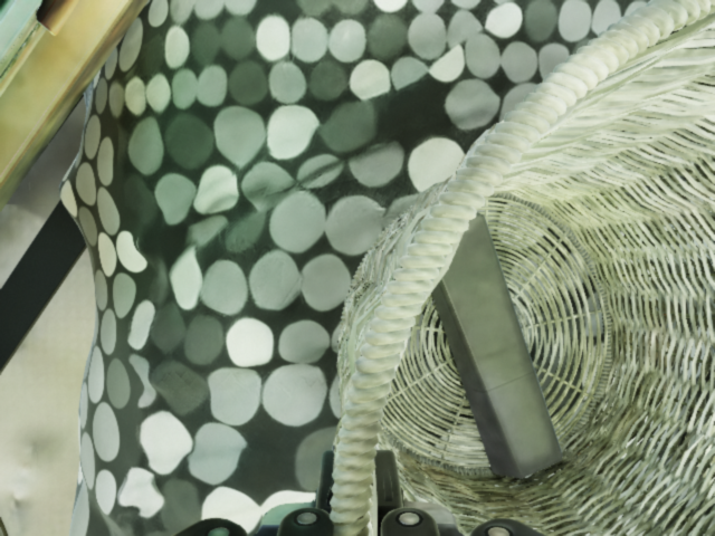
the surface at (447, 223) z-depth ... 122 mm
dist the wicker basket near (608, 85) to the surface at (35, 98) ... 411 mm
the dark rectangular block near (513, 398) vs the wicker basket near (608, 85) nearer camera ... The wicker basket
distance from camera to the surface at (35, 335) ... 1157 mm
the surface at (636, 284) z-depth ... 389 mm
